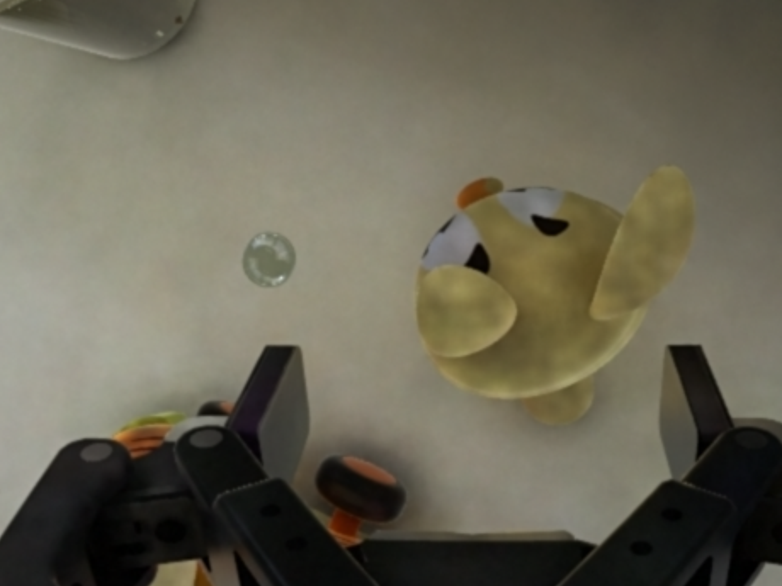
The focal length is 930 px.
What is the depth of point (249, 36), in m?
0.309
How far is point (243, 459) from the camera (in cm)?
14.3
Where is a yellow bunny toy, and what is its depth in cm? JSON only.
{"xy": [561, 267], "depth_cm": 19.9}
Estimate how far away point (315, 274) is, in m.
0.299
